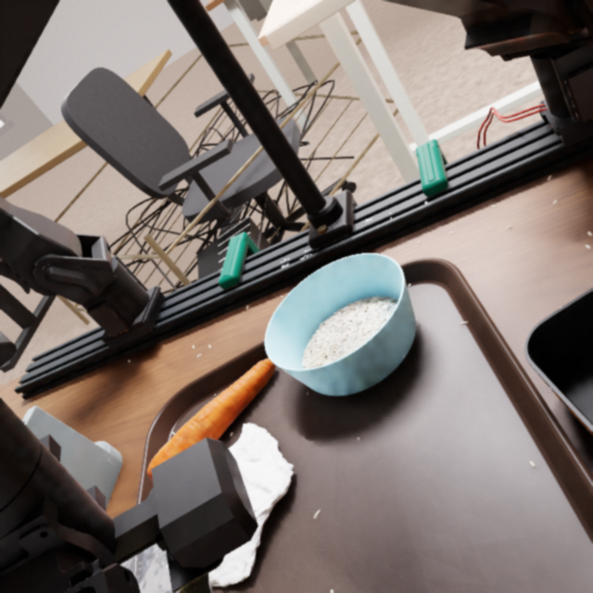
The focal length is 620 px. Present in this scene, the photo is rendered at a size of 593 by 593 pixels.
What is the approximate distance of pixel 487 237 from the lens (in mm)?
512

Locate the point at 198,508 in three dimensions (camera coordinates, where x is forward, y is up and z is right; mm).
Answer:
(293, -100, -46)

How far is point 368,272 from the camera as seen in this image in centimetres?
50.1

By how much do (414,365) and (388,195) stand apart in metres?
0.226

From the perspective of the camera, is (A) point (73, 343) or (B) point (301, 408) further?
(A) point (73, 343)

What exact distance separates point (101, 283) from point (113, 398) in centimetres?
12.5

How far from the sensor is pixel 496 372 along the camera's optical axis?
15.73 inches

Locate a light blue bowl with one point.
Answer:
(290, 342)

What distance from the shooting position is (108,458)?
1.803ft

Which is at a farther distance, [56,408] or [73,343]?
[73,343]

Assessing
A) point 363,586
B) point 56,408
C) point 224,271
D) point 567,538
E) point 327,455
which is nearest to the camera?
point 567,538

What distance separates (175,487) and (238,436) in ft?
0.610

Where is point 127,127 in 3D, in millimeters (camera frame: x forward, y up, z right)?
(2113, 575, -575)

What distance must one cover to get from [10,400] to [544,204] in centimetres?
67.8

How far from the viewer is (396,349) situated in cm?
43.5

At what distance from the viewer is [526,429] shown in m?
0.358

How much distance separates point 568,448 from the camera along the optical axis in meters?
0.319

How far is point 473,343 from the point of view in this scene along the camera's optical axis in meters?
0.429
